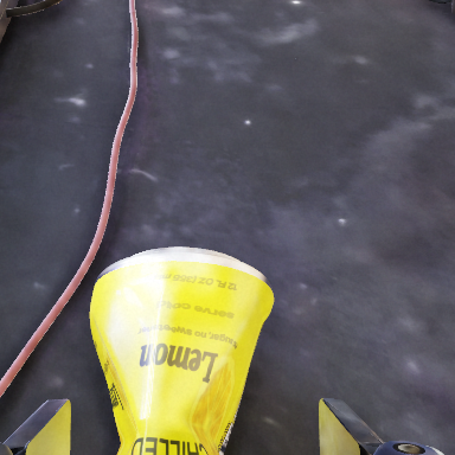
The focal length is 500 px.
[request] What about the keyboard cable at 8,12, within 20 cm of the jaw tips? Write 1 for yes and 0 for no.
[reply] 0
[request] What about the surface at 232,123, within 9.5 cm of the jaw tips? Write 1 for yes and 0 for no.
[reply] 0
[request] What about the surface at 292,398, within 20 cm of the jaw tips? Write 1 for yes and 0 for no.
[reply] 1
